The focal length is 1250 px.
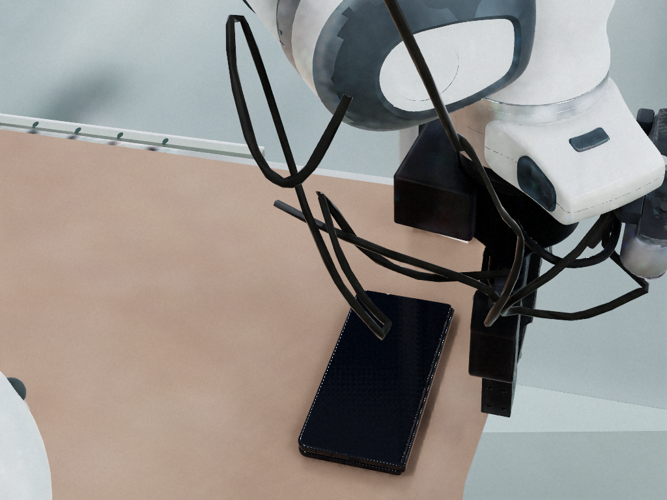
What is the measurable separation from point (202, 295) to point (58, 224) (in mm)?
155

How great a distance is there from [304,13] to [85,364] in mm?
413

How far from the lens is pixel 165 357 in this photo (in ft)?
2.98

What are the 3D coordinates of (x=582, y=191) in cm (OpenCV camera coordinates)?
(12.6, -3.0, 63.1)

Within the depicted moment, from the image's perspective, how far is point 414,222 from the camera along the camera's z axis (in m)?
0.73

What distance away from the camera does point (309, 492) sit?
0.81 metres

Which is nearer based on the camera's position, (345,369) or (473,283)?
(473,283)

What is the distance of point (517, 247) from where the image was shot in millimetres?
570

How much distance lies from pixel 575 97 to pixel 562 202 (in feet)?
0.19

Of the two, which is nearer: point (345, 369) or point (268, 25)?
point (268, 25)

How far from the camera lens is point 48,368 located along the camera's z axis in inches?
35.70

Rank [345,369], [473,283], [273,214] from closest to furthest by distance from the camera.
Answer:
1. [473,283]
2. [345,369]
3. [273,214]

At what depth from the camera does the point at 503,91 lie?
2.108 feet

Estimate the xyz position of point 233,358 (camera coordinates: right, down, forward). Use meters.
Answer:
(-0.073, 0.079, 0.906)

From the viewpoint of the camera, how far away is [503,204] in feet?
2.30

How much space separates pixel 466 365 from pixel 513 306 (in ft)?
0.61

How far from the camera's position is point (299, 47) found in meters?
0.59
